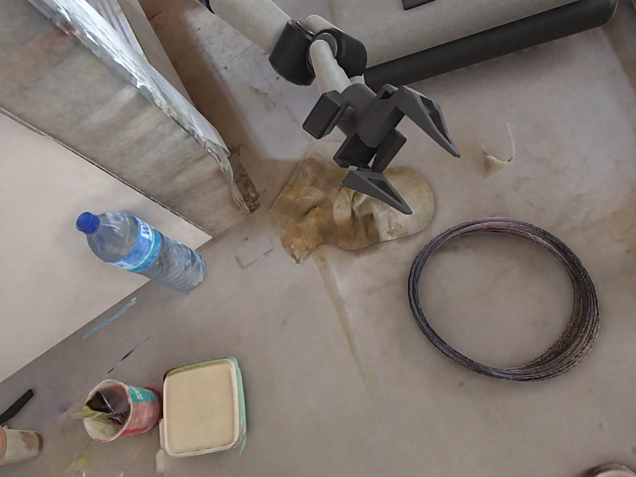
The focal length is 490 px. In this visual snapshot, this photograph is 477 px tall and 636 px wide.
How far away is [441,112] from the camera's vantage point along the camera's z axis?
52.8 cm

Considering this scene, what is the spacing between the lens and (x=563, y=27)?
0.846 metres

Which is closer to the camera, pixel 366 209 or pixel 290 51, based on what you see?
pixel 290 51

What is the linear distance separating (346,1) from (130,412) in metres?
0.834

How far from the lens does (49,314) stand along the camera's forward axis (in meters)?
1.002

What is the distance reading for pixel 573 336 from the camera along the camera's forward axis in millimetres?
759

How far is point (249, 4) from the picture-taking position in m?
0.614

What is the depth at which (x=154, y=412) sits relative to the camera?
94.2cm

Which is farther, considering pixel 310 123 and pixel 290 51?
pixel 290 51

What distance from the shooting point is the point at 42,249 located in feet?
2.761

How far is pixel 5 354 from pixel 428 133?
101.9cm

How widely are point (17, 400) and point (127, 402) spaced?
30.1 centimetres

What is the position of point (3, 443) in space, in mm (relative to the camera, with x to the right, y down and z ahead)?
(-607, 395, 940)

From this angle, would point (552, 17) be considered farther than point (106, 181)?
Yes

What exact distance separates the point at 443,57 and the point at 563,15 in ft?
0.668

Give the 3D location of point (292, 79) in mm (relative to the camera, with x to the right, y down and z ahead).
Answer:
(-31, -197, 603)

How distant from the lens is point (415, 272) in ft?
2.784
